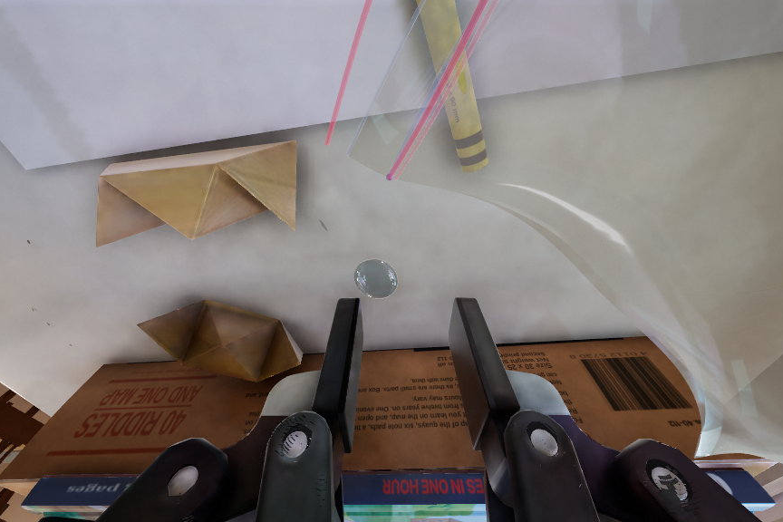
### How far forward, along the gripper's axis, is the glass gem from the tips of the jaws? Write numbers in words.
Fifteen millimetres

### distance from fingertips to the spot at pixel (78,147)? Write numbers in words.
One hundred eighteen millimetres

